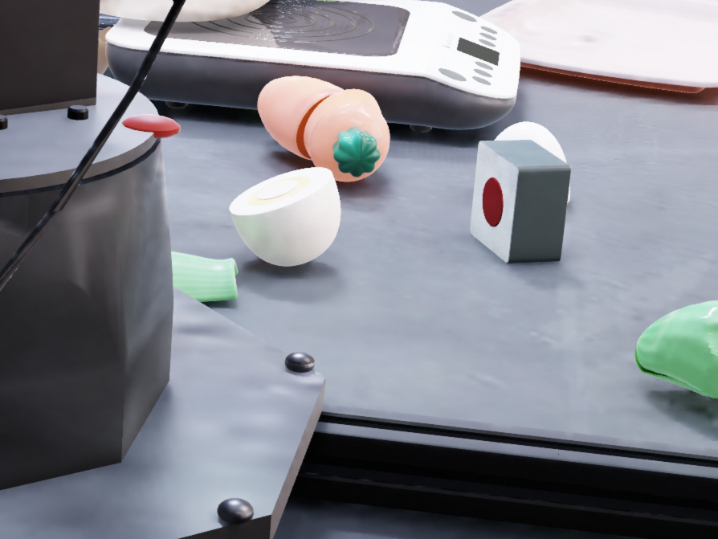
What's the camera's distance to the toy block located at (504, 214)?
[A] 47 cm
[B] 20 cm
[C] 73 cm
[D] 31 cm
[C]
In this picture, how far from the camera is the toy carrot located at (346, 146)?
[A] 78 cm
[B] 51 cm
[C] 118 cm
[A]
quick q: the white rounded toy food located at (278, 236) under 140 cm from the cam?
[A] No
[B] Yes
[B]
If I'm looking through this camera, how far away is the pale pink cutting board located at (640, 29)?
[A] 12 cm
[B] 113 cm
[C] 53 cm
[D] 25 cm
[B]
